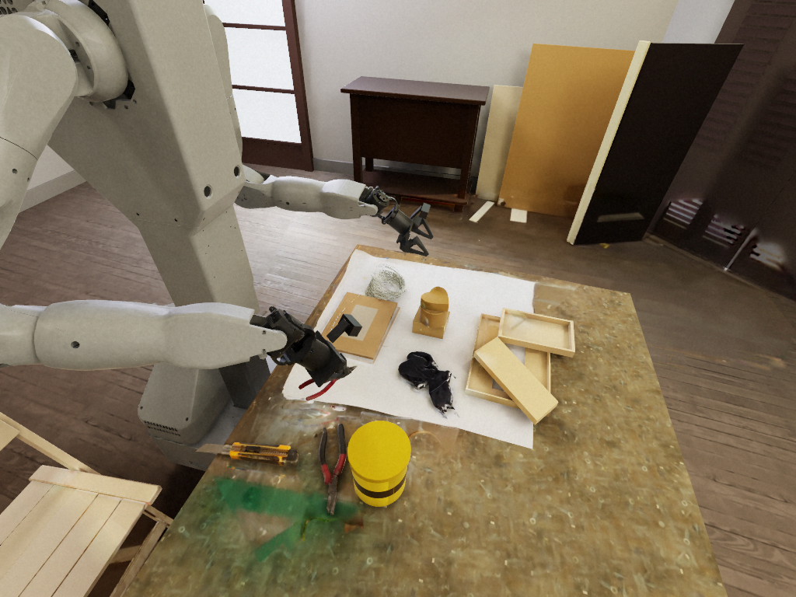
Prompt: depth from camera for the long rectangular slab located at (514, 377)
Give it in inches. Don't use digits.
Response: thirty-seven inches

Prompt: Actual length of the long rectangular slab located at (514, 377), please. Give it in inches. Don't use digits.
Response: nine inches

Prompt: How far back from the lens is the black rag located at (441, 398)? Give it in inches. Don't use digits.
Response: thirty-six inches

